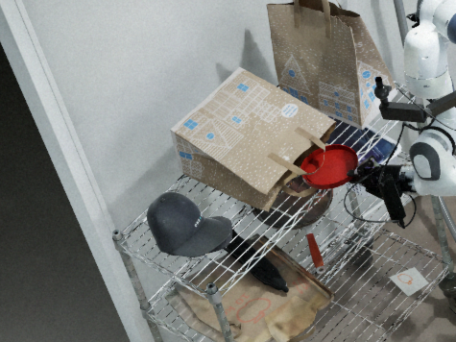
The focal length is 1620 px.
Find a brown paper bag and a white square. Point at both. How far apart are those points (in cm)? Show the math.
Brown paper bag: pixel (242, 143), depth ≈ 452.8 cm
White square: pixel (412, 276), depth ≈ 518.8 cm
Offset across the image ≈ 71.5 cm
Depth offset = 518.8 - 452.8 = 66.0 cm
Distance = √(offset across the image² + depth offset²) = √(71.5² + 66.0²) = 97.3 cm
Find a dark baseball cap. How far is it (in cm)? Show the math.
Pixel: (193, 237)
Opposite edges: (149, 206), (211, 251)
Apparent size = √((211 - 149)² + (251 - 206)²) = 77 px
Actual size ≈ 22.1 cm
Distance from the camera = focal length · actual size / apparent size = 1620 · 22.1 / 77 = 465.0 cm
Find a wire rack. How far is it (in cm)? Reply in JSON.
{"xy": [364, 259], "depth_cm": 555.6}
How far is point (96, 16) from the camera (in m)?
4.55
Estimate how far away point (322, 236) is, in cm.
559.3
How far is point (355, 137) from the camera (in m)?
4.88
